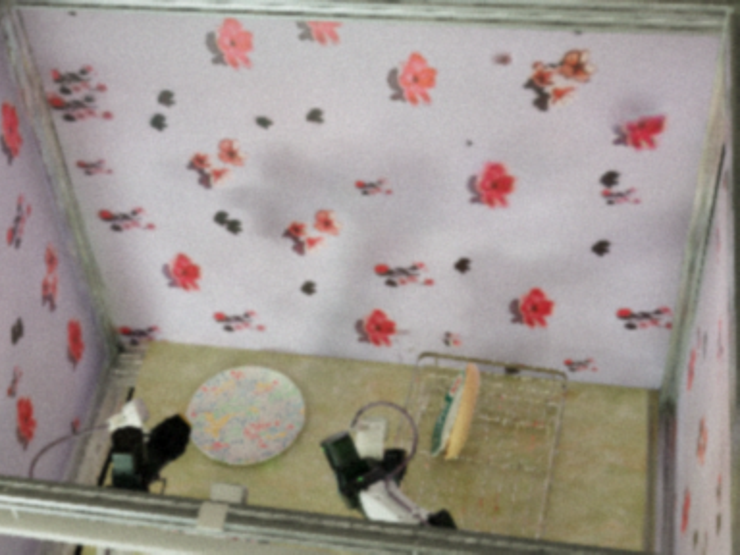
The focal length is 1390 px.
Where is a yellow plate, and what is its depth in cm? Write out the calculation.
Location: (459, 428)
Edges: (453, 456), (475, 367)
Size in the image = sqrt((475 - 453)^2 + (456 - 367)^2) = 92 px
Actual size ≈ 17.8 cm
Distance from the camera = focal length * actual size / size in the image = 1390 * 17.8 / 92 = 268.9 cm
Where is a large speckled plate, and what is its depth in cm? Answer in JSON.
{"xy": [234, 432], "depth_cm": 289.9}
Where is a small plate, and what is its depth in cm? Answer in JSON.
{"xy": [455, 403], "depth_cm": 279.5}
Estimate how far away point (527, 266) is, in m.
2.674
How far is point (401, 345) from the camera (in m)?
2.930
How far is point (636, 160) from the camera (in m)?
2.413
